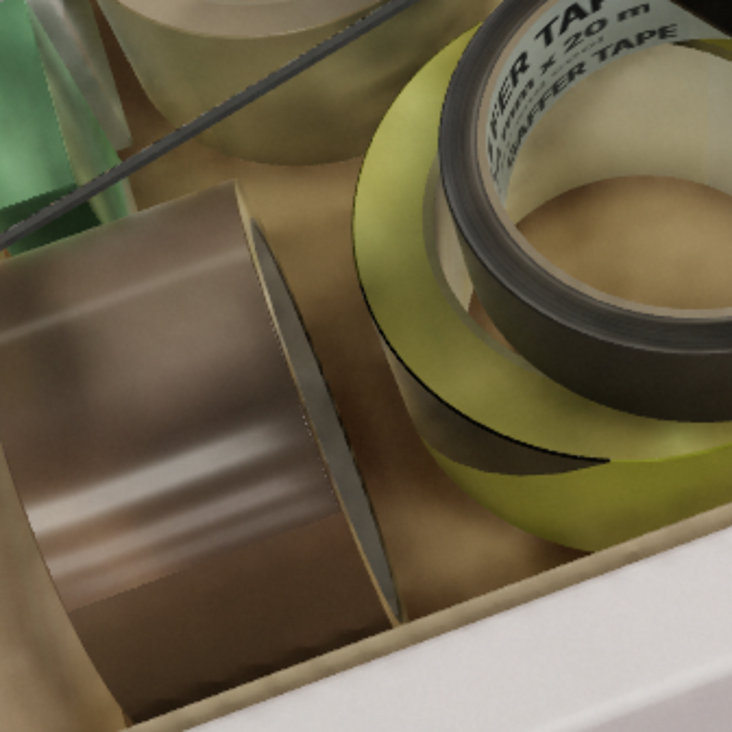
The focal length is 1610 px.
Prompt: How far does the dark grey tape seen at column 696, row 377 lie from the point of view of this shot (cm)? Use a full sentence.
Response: Looking through the camera, the dark grey tape seen at column 696, row 377 is about 26.1 centimetres away.

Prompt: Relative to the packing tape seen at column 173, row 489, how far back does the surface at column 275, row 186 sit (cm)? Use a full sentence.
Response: Measured from the camera, the surface at column 275, row 186 sits behind the packing tape seen at column 173, row 489 by 13.1 centimetres.

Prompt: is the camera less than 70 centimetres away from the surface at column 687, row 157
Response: Yes.

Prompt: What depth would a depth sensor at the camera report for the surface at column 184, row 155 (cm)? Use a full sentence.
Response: The z-distance from the camera to the surface at column 184, row 155 is 39.3 centimetres.

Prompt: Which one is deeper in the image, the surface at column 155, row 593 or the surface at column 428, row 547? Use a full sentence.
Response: Comparing the surface at column 155, row 593 and the surface at column 428, row 547, the more distant object is the surface at column 428, row 547.

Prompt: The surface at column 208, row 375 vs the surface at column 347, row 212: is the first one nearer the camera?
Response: Yes.

